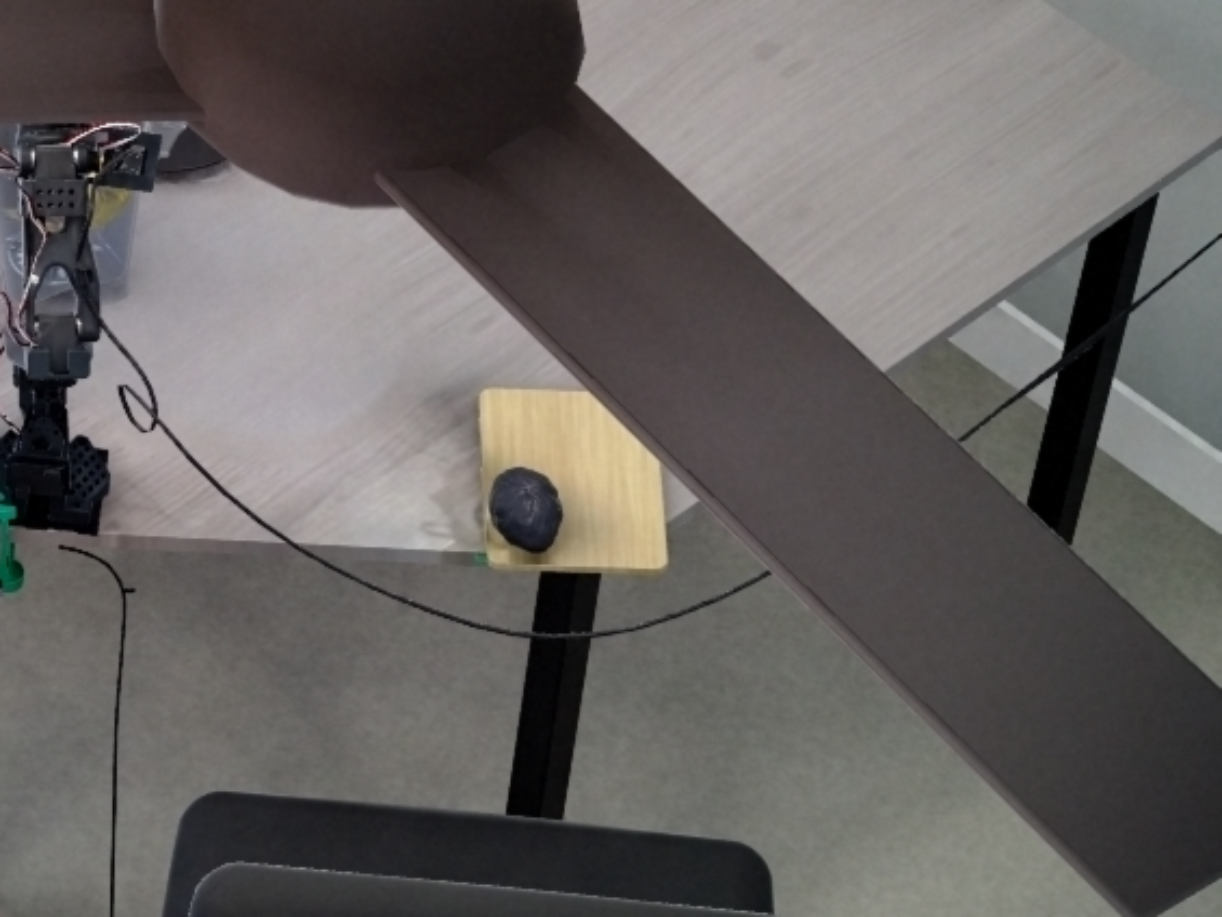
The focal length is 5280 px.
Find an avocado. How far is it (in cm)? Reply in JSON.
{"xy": [537, 507], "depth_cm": 430.3}
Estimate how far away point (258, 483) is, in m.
4.37
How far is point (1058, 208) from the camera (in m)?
4.68
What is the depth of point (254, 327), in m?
4.50
